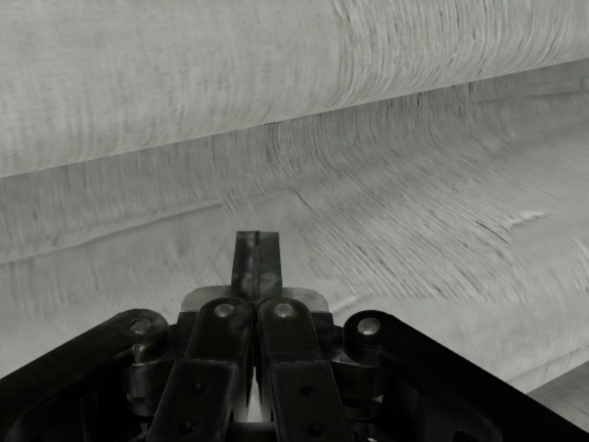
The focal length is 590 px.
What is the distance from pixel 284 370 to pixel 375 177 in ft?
0.98

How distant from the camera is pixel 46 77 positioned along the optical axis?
0.17 metres

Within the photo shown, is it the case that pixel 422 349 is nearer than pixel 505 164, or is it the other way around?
pixel 422 349

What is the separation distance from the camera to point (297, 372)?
0.359 feet

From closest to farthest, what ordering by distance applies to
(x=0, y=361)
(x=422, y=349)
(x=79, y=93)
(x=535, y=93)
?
(x=422, y=349), (x=79, y=93), (x=0, y=361), (x=535, y=93)

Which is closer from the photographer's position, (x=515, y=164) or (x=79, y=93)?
(x=79, y=93)

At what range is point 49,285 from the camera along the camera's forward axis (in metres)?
0.28

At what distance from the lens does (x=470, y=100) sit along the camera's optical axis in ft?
1.50

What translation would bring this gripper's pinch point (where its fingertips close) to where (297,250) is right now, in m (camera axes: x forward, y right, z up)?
(0.148, 0.013, -0.004)

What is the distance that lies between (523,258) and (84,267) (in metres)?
0.24

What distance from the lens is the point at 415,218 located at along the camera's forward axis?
1.189ft

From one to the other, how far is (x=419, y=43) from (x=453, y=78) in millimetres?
38

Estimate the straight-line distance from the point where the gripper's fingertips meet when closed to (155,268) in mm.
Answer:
140

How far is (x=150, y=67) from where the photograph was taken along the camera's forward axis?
0.19 metres

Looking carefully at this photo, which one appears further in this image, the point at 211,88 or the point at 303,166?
the point at 303,166

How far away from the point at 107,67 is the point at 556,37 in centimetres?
23.5

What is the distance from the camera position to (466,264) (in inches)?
12.91

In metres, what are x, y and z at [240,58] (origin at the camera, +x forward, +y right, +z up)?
(0.207, -0.019, 0.057)

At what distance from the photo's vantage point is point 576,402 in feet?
1.93

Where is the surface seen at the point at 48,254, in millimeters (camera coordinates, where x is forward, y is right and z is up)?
(298, -127, -17)

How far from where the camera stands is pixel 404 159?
418mm

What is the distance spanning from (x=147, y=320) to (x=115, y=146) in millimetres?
90

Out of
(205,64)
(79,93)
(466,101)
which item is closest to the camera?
(79,93)

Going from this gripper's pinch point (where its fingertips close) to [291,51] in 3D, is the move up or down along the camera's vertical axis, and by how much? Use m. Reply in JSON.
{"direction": "up", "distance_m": 0.075}

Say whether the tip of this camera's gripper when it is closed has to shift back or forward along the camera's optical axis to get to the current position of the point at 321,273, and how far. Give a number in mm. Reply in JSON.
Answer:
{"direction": "forward", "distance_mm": 132}

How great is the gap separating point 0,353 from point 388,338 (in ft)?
0.63

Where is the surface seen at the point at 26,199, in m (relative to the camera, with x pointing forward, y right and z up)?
(0.301, -0.140, 0.011)
